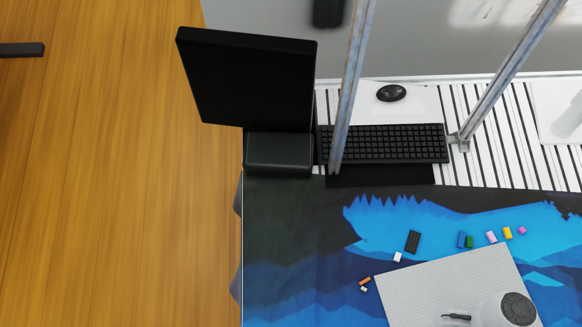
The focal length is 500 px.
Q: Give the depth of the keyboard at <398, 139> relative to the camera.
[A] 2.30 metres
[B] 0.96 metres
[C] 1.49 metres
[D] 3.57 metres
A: C
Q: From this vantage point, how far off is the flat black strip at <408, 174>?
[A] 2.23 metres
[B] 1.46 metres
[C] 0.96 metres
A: B
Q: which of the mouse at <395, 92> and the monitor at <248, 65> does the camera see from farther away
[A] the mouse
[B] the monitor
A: A
